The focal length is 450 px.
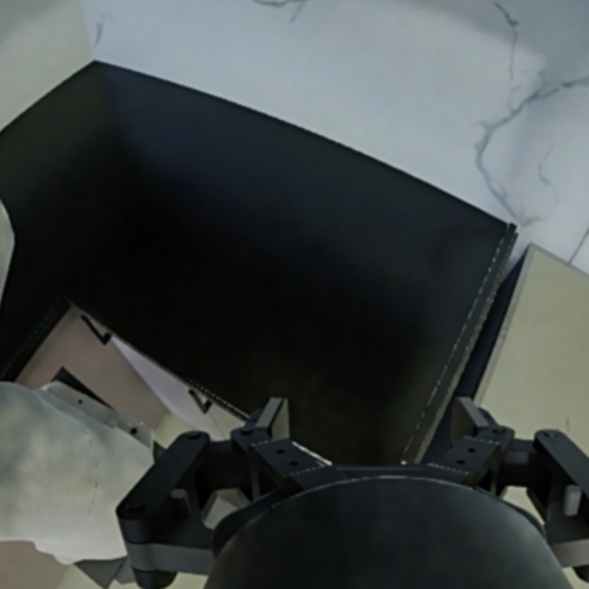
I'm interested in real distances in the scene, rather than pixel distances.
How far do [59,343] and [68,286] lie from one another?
0.447 ft

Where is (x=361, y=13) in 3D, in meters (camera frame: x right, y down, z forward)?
(0.093, -0.461, 0.640)

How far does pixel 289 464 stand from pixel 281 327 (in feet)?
1.83

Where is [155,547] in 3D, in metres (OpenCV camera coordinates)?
(-0.037, 0.063, 0.100)

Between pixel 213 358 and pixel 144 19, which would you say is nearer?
pixel 213 358

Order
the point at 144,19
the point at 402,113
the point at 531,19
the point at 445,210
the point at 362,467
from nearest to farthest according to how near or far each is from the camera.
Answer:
1. the point at 362,467
2. the point at 531,19
3. the point at 402,113
4. the point at 445,210
5. the point at 144,19

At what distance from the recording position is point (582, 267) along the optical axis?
2.459 ft

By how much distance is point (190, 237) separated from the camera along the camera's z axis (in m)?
0.76

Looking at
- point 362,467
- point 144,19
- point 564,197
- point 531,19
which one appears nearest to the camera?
point 362,467

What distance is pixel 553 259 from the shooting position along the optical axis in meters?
0.75

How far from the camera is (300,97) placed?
85.6 cm

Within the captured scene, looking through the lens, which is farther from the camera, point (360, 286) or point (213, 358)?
point (360, 286)

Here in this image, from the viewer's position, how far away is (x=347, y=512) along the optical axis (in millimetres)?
62

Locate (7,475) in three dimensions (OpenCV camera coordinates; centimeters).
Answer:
(-16.9, 9.8, 21.2)

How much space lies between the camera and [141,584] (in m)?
0.10

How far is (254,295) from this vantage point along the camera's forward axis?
70.4 centimetres

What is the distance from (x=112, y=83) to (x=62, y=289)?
61.9 centimetres

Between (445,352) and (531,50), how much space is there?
0.48 m

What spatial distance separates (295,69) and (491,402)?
691 mm

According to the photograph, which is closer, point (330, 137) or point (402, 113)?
point (402, 113)

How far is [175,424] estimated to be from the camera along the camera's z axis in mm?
1435

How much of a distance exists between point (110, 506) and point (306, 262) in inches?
19.41

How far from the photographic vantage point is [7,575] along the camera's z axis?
821 millimetres
